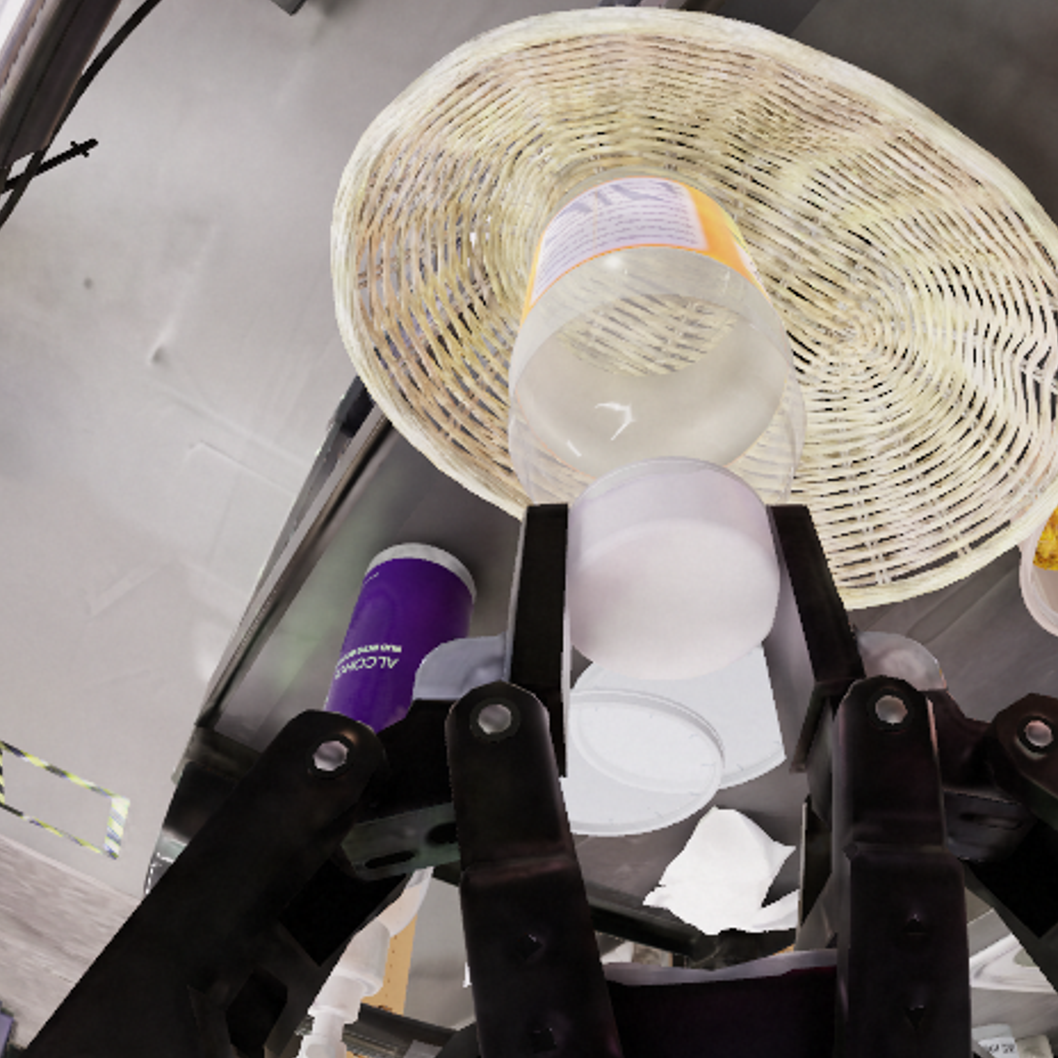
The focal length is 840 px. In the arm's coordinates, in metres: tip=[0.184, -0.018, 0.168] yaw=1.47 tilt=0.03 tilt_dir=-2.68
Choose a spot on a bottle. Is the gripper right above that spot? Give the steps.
Bottle: at (605, 343)
Where the gripper would land: (639, 272)
Offset right in the image ≈ -0.010 m
Offset up in the image ≈ 0.023 m (measured in the arm's xy plane; from this camera angle, the point appears below the landing spot)
Image right, in the arm's axes = (cos(yaw), sin(yaw)) = (cos(1.47), sin(1.47)) = (0.101, 0.995)
Image up, in the arm's axes = (-sin(yaw), cos(yaw)) = (-0.995, 0.101)
Move = offset right · image right + offset up · image up = -0.010 · (0.101, 0.995) + 0.023 · (-0.995, 0.101) = (-0.024, -0.008) m
New position = tip + move = (0.184, -0.018) + (-0.024, -0.008) = (0.160, -0.026) m
Length of the move = √((-0.024)² + (-0.008)²) = 0.025 m
Lined up (within 0.02 m)? 0.025 ≥ 0.02, so no
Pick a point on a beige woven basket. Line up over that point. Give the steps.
Beige woven basket: at (696, 49)
Where the gripper would land: (639, 272)
Offset right in the image ≈ 0.011 m
Offset up in the image ≈ 0.066 m
Image right, in the arm's axes = (cos(yaw), sin(yaw)) = (cos(1.47), sin(1.47)) = (0.101, 0.995)
Image up, in the arm's axes = (-sin(yaw), cos(yaw)) = (-0.995, 0.101)
Move = offset right · image right + offset up · image up = 0.011 · (0.101, 0.995) + 0.066 · (-0.995, 0.101) = (-0.065, 0.018) m
New position = tip + move = (0.184, -0.018) + (-0.065, 0.018) = (0.119, 0.000) m
Length of the move = √((-0.065)² + 0.018²) = 0.067 m
Lined up already (within 0.02 m)? 0.067 ≥ 0.02, so no
